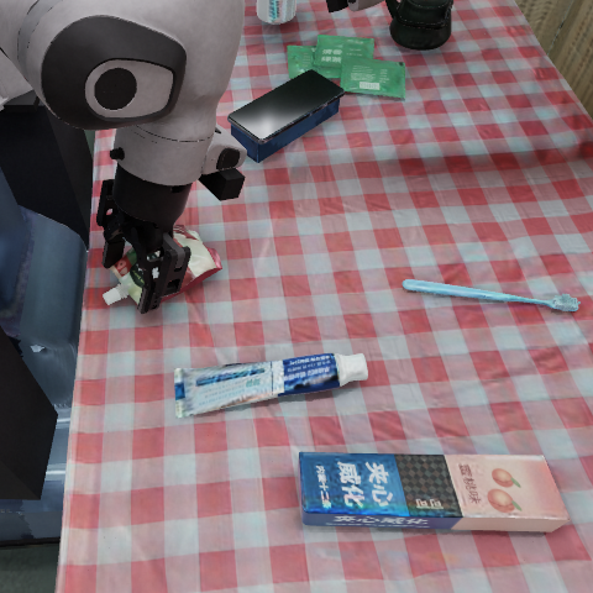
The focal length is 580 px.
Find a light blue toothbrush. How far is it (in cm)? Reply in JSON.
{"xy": [567, 304], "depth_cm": 62.7}
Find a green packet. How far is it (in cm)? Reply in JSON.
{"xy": [345, 45], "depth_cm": 94.1}
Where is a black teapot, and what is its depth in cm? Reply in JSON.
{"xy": [410, 27], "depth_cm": 91.5}
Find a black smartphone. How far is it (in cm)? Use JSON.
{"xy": [278, 104], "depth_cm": 79.8}
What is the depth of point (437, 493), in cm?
49.4
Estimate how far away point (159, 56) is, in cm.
42.4
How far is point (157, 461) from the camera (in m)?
0.562
